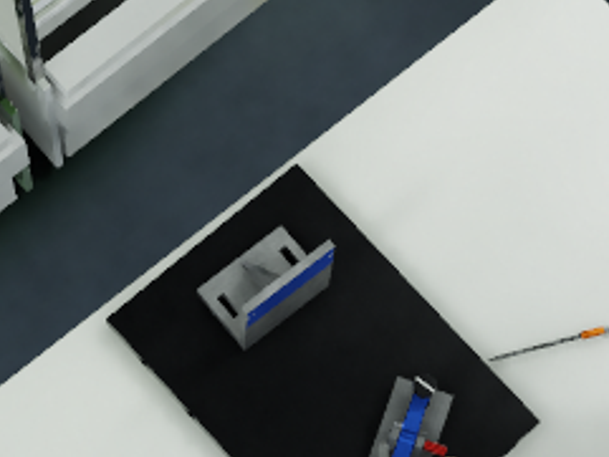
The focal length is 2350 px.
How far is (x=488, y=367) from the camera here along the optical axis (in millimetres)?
2577

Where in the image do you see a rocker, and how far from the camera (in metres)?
[408,438], 2.495 metres

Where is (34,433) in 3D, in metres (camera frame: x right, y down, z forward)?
(-0.293, 0.222, 2.555)

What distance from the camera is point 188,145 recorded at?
11.310ft

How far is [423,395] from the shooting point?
249.3 cm

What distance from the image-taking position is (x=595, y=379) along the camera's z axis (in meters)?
2.600

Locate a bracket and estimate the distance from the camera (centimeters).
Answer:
(253, 296), 257.8 centimeters

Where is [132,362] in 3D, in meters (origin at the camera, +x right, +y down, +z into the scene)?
(-0.189, 0.147, 2.586)

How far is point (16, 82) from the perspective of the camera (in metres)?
3.244

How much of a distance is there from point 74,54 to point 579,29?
76.0 centimetres

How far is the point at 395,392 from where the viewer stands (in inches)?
99.67

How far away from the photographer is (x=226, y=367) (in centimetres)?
256.5

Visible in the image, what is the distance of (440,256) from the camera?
264.2 cm
